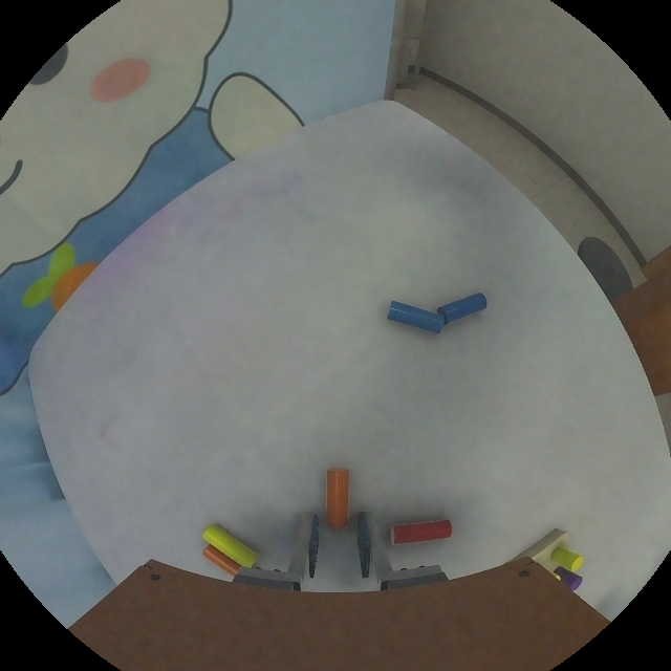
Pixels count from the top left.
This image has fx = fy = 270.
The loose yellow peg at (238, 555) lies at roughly 14 cm from the camera.
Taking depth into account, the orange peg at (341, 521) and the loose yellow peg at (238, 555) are 8 cm apart.
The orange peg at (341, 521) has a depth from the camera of 15 cm.
